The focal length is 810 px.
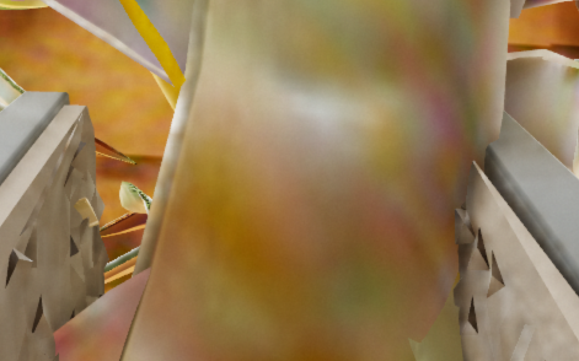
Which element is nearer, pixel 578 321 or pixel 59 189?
pixel 578 321

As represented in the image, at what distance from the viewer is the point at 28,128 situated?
6.6 cm

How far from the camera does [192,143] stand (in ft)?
0.207

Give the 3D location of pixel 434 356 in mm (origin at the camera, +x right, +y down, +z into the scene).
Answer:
(11, 13, 61)

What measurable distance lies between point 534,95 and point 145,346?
1.64 inches

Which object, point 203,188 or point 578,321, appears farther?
point 203,188

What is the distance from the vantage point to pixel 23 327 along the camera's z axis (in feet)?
0.176

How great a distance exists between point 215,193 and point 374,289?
0.045 feet

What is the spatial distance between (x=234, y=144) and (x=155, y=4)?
0.059 ft

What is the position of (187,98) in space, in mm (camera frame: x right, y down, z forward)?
(-8, -7, 67)

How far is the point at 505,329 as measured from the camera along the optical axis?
0.163ft

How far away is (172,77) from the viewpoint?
0.231 feet

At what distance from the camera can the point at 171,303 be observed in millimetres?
62

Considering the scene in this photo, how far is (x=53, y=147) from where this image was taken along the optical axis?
2.52 inches

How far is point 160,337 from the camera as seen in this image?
0.203ft

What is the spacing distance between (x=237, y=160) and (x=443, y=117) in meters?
0.016

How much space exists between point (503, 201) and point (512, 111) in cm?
2.2

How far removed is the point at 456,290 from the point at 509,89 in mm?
22

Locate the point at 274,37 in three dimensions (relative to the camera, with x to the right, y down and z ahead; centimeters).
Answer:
(-0.1, -1.0, 5.9)

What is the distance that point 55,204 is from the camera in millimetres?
62
